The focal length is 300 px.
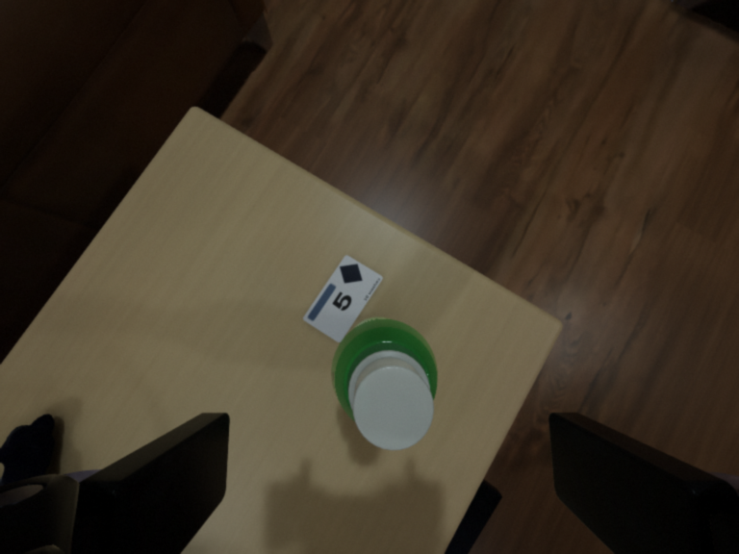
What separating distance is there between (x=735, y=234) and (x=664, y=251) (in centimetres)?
19.8

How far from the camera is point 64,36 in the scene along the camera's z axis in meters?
0.451

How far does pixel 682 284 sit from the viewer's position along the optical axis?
0.775m

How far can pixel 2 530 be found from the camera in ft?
0.104

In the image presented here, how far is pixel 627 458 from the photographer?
5.6 centimetres

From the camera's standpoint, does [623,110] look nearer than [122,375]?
No

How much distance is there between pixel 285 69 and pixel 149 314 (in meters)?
0.817

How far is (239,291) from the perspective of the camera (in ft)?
1.077

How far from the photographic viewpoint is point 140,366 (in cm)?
31.9

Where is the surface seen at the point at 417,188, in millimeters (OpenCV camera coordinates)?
(128, -236, 807)

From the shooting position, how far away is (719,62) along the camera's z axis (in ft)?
2.790

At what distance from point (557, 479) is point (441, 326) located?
24.8 cm

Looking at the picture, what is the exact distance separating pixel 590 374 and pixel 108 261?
973 mm

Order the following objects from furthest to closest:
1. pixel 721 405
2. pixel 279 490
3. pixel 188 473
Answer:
pixel 721 405 → pixel 279 490 → pixel 188 473

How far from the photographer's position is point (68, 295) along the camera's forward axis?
1.076 feet

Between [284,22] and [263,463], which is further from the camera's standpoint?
[284,22]

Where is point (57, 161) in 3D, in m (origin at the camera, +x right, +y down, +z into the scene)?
(-0.558, -0.207, 0.537)
